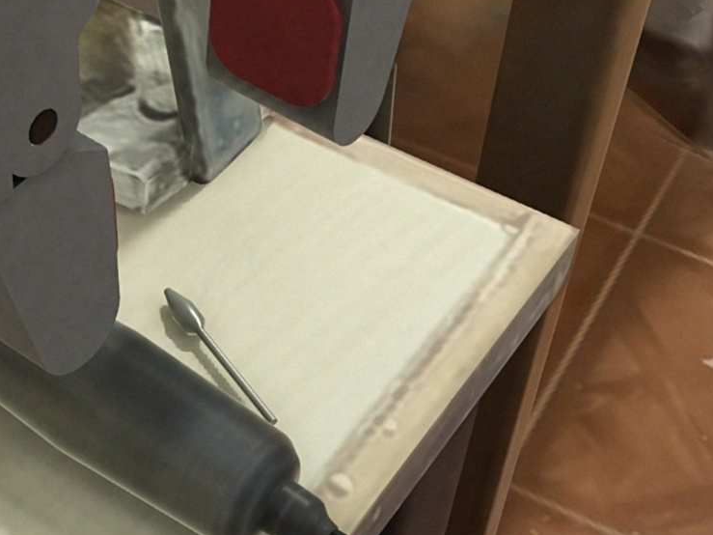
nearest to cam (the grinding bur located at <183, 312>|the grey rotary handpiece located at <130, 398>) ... the grey rotary handpiece
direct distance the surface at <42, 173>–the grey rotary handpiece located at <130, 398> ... 91 mm
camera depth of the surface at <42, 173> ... 210 mm
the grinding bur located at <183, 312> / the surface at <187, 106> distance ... 59 mm
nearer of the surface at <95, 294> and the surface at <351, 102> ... the surface at <95, 294>
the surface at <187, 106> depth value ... 366 mm
